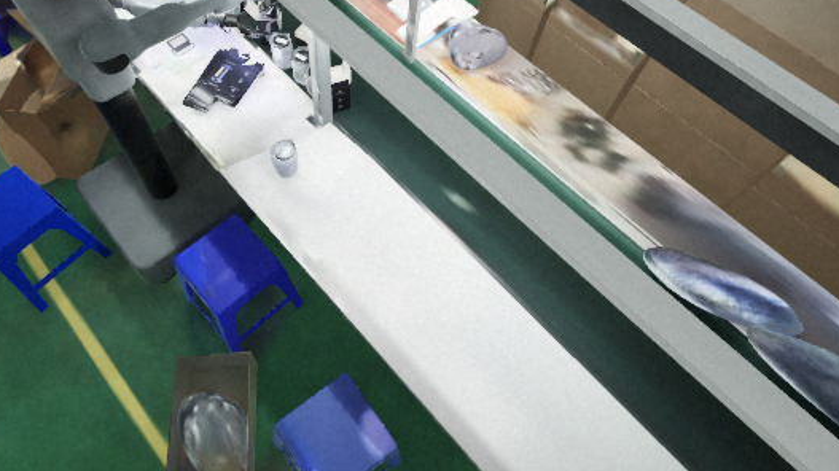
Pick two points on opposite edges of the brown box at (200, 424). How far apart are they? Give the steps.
True size ≈ 31.0 cm
Endpoints: (170, 423), (256, 426)
Size in pixels = √((256 - 170)² + (426 - 423)²) = 86 px
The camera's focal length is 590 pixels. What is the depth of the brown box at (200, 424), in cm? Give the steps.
Depth = focal length · true size / size in pixels = 590 · 31.0 / 86 = 212.7 cm
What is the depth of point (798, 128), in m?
1.374
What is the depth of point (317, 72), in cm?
188.4
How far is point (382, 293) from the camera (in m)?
1.820
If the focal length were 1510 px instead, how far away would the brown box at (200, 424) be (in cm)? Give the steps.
Depth = focal length · true size / size in pixels = 1510 · 31.0 / 86 = 544.3 cm
